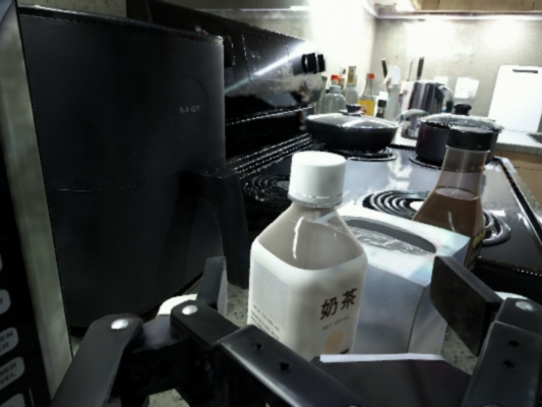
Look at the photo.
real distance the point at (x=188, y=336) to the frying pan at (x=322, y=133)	929 mm
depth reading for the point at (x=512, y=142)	1715 mm
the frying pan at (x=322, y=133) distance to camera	987 mm
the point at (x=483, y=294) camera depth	124 mm
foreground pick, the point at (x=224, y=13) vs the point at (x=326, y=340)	The point at (x=326, y=340)
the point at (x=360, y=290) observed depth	220 mm
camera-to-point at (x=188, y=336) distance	98 mm
